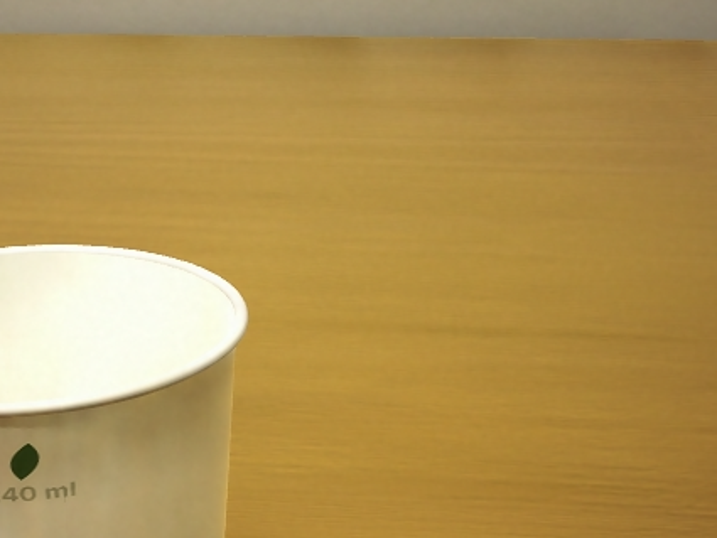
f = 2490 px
I'd like the distance from the camera to the spot at pixel (x=469, y=486). Report lengths in mm. Reply in plain English.
Answer: 665 mm or so.
distance from camera to the white paper cup @ (x=76, y=476), in mm? Reply in plain English.
Answer: Approximately 457 mm.
camera-to-spot at pixel (x=68, y=292) minus camera-to-spot at pixel (x=51, y=444), in mm? Reply in plain English.
Answer: About 76 mm further away.
Compare the depth of the spot at pixel (x=414, y=393) and the spot at pixel (x=296, y=108); which is closer to the camera? Reply in plain English.
Answer: Should be the spot at pixel (x=414, y=393).
How far is the spot at pixel (x=572, y=48) from where the picture was taken, in mm? Reply in plain English.
Answer: It's 1091 mm away.
